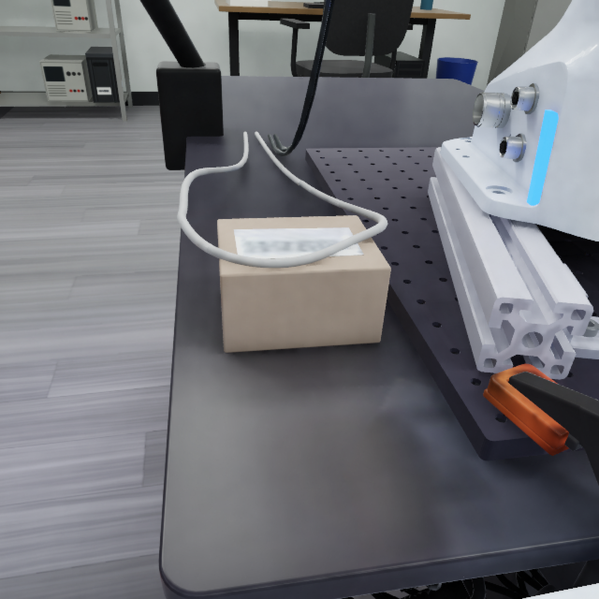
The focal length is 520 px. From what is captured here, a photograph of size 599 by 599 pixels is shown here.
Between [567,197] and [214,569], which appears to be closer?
[214,569]

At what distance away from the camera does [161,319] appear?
1.56 m

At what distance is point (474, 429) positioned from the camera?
23.7 centimetres

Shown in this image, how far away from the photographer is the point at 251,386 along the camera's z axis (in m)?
0.27

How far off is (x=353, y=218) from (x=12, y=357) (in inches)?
52.95

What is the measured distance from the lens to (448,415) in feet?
0.84

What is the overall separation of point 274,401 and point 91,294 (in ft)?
5.10

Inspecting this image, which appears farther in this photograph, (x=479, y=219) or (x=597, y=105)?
(x=479, y=219)

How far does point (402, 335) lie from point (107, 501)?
92.4cm

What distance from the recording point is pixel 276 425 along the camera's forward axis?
0.807 ft

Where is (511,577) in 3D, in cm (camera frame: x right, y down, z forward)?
(16.8, 22.0, 40.8)

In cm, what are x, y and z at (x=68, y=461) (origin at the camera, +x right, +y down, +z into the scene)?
(-49.4, 34.8, 110.5)

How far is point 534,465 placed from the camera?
0.23m

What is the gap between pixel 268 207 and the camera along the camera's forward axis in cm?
48.0

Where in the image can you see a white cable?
[363, 212]

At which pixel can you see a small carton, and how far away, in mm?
[313, 304], 282 mm

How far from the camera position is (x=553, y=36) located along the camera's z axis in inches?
12.37

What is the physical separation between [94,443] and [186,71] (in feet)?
2.79

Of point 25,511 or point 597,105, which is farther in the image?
point 25,511
